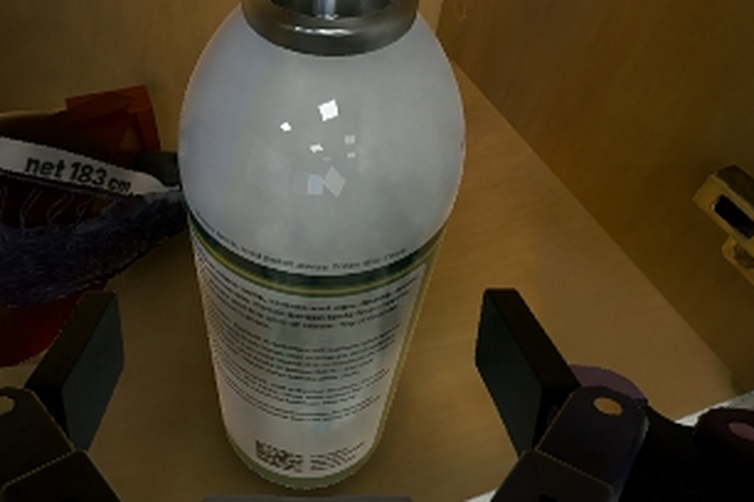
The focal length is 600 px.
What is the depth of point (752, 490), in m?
0.085
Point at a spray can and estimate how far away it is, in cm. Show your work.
Location: (294, 311)
Edges: (177, 137), (448, 221)
Size in pixels = sqrt((448 - 177)^2 + (221 - 137)^2) = 284 px
Actual size: about 5.9 cm
Distance = focal length * actual size / size in pixels = 600 * 5.9 / 284 = 12.5 cm
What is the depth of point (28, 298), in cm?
21.9
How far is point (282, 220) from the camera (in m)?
0.113
